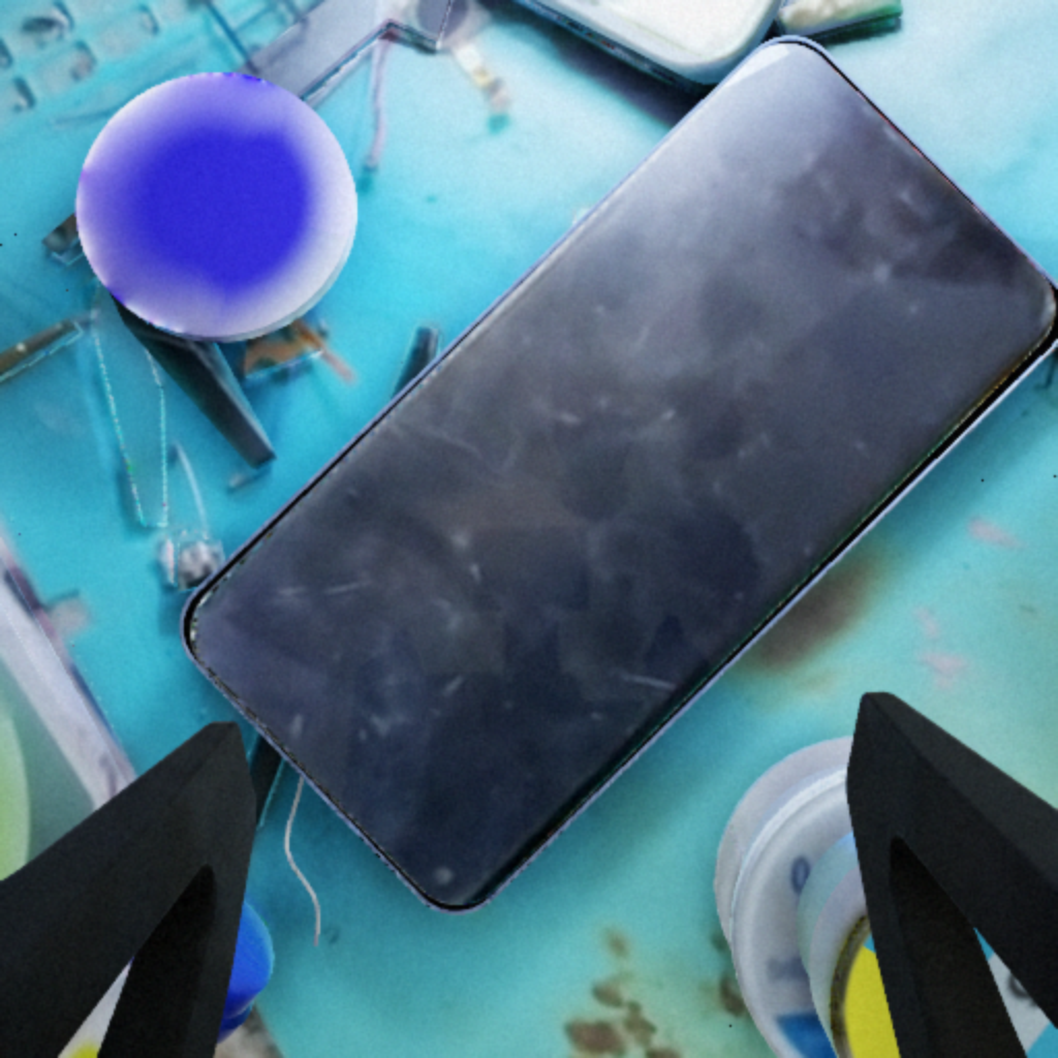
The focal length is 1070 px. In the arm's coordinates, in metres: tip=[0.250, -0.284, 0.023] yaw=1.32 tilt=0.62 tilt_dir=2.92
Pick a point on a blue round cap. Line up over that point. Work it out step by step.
Blue round cap: pixel (213, 172)
Going straight down, the gripper lands at: (557, 687)
Offset right in the picture: about -0.061 m
Offset up in the picture: about 0.093 m
Picture right, in the arm's axes = (cos(yaw), sin(yaw)) = (cos(1.32), sin(1.32)) = (0.248, 0.969)
Picture up, in the arm's axes = (-sin(yaw), cos(yaw)) = (-0.969, 0.248)
Move = offset right * picture right + offset up * picture up = -0.061 * (0.248, 0.969) + 0.093 * (-0.969, 0.248) = (-0.105, -0.036) m
New position = tip + move = (0.250, -0.284) + (-0.105, -0.036) = (0.145, -0.320) m
Length of the move = sqrt((-0.105)^2 + (-0.036)^2) = 0.111 m
Lined up before the move (within 0.02 m)? 0.111 >= 0.02, so no
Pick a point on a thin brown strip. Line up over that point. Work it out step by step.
Thin brown strip: pixel (9, 362)
Going straight down, the gripper lands at: (557, 687)
Offset right in the picture: about -0.106 m
Offset up in the picture: about 0.063 m
Picture right, in the arm's axes = (cos(yaw), sin(yaw)) = (cos(1.32), sin(1.32)) = (0.248, 0.969)
Picture up, in the arm's axes = (-sin(yaw), cos(yaw)) = (-0.969, 0.248)
Move = offset right * picture right + offset up * picture up = -0.106 * (0.248, 0.969) + 0.063 * (-0.969, 0.248) = (-0.087, -0.087) m
New position = tip + move = (0.250, -0.284) + (-0.087, -0.087) = (0.163, -0.371) m
Length of the move = sqrt((-0.087)^2 + (-0.087)^2) = 0.123 m
Lined up before the move (within 0.02 m)? 0.123 >= 0.02, so no
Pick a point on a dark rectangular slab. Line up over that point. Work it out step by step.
Dark rectangular slab: pixel (864, 530)
Going straight down, the gripper lands at: (557, 687)
Offset right in the picture: about 0.055 m
Offset up in the picture: about 0.027 m
Picture right, in the arm's axes = (cos(yaw), sin(yaw)) = (cos(1.32), sin(1.32)) = (0.248, 0.969)
Picture up, in the arm's axes = (-sin(yaw), cos(yaw)) = (-0.969, 0.248)
Move = offset right * picture right + offset up * picture up = 0.055 * (0.248, 0.969) + 0.027 * (-0.969, 0.248) = (-0.013, 0.060) m
New position = tip + move = (0.250, -0.284) + (-0.013, 0.060) = (0.237, -0.224) m
Length of the move = sqrt((-0.013)^2 + 0.060^2) = 0.061 m
Lined up before the move (within 0.02 m)? 0.061 >= 0.02, so no
